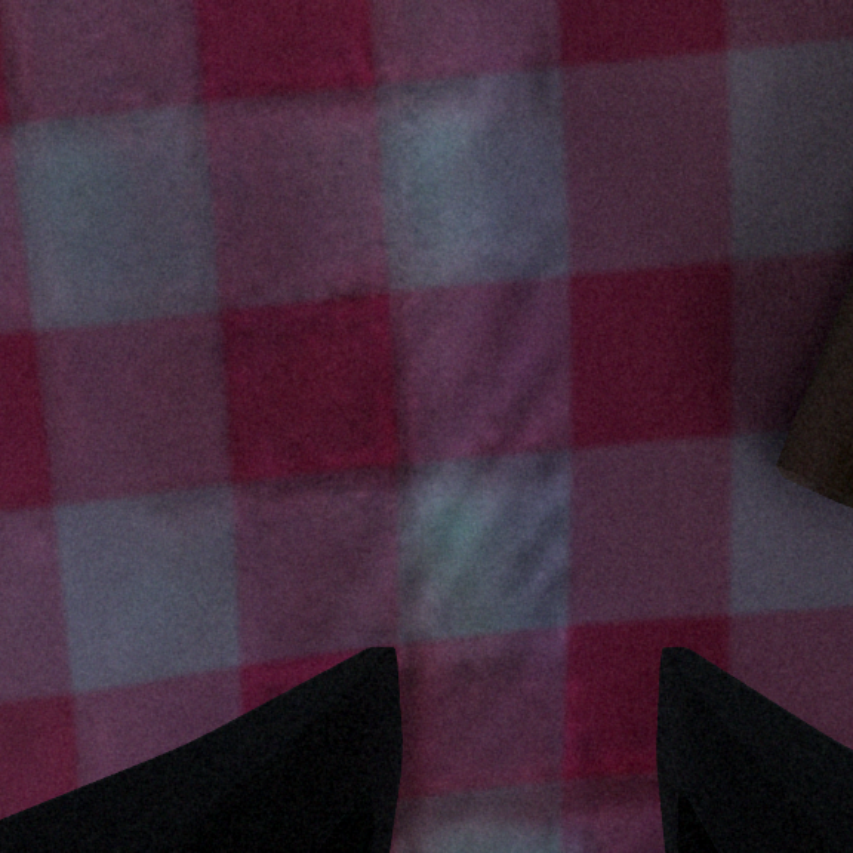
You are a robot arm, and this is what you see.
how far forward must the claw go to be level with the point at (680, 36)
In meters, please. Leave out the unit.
0.080

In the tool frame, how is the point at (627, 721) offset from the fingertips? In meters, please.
right 0.015 / down 0.040 / forward 0.049

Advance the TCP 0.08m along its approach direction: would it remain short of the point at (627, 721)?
no

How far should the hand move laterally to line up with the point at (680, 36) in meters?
right 0.024

